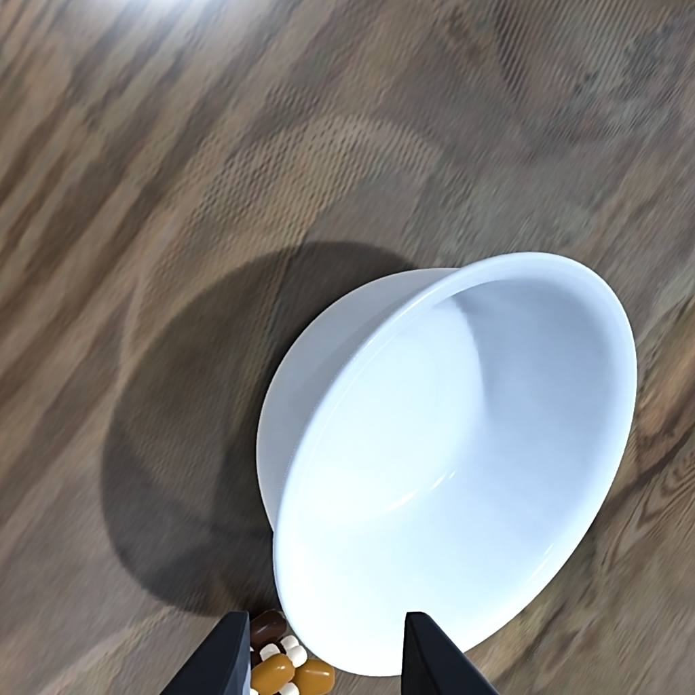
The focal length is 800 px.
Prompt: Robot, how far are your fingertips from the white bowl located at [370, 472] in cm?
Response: 13.2

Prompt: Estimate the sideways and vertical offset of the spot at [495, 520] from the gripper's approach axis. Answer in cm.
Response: right 5.3 and down 6.0

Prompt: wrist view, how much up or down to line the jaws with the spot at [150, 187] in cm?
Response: up 4.8

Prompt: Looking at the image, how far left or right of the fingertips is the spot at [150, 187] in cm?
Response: left 3.9

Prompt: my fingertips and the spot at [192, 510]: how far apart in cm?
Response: 11.4

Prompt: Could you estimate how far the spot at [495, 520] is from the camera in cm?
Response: 24.8

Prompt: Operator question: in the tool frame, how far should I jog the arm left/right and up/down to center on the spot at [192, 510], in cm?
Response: left 3.7 and down 4.2

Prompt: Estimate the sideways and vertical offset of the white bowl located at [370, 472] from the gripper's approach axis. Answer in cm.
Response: right 1.4 and down 4.5

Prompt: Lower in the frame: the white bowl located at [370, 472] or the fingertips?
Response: the fingertips

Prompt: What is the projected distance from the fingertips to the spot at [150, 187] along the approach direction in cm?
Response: 9.3

